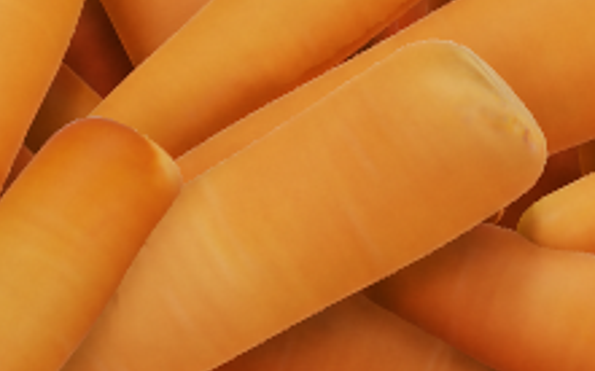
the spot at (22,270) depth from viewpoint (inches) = 24.1
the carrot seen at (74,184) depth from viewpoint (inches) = 24.4
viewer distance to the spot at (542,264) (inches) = 25.6
